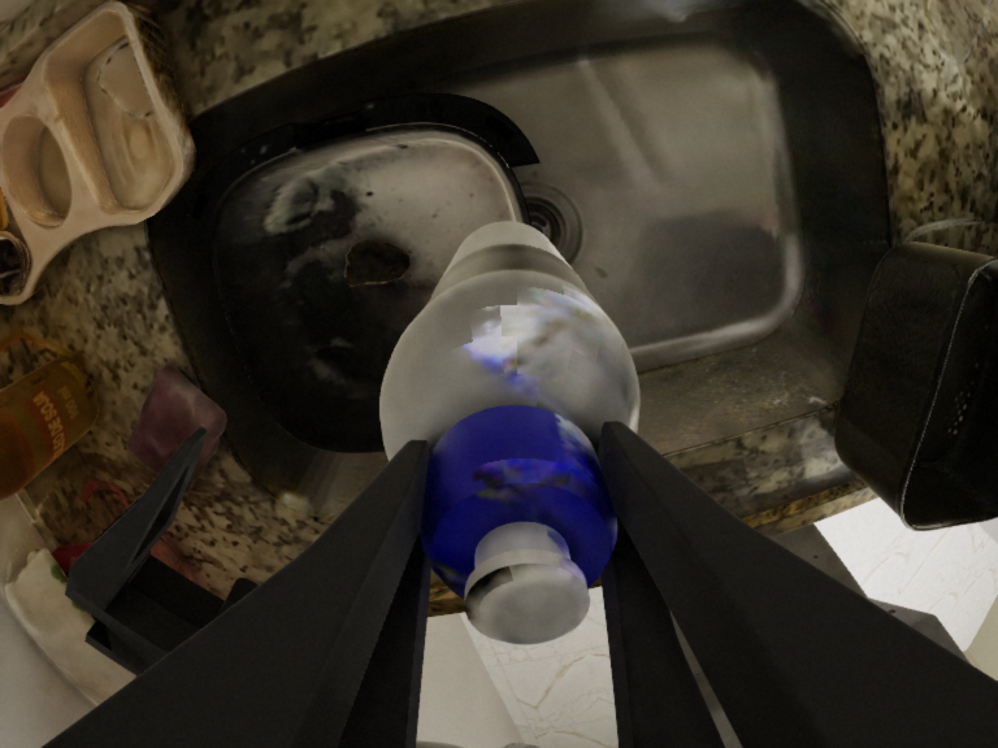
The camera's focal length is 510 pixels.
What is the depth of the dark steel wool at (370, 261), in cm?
44.6
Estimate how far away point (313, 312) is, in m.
0.463
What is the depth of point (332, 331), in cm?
47.5
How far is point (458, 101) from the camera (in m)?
0.276
